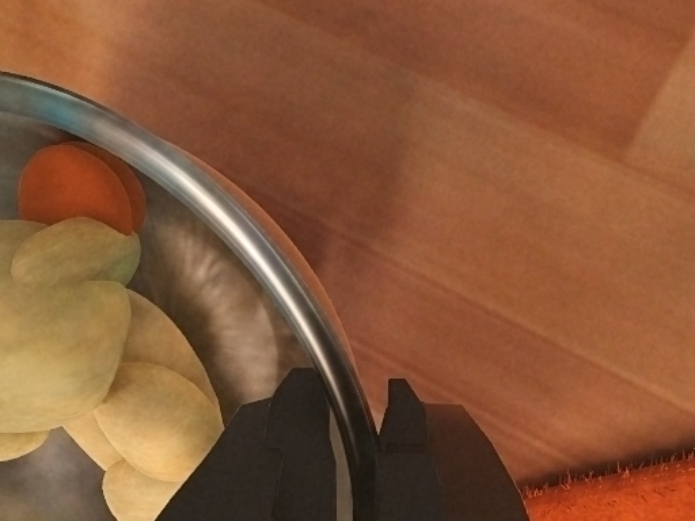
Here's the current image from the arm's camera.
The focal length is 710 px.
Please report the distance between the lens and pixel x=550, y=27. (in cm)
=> About 9.5cm from the camera.
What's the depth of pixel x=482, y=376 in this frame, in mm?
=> Depth: 119mm.
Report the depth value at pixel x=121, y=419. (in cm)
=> The depth is 9.8cm.
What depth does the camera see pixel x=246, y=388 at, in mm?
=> It's 119mm away.
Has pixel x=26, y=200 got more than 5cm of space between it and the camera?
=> Yes
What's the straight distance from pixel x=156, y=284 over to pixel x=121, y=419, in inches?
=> My estimate is 1.0in.
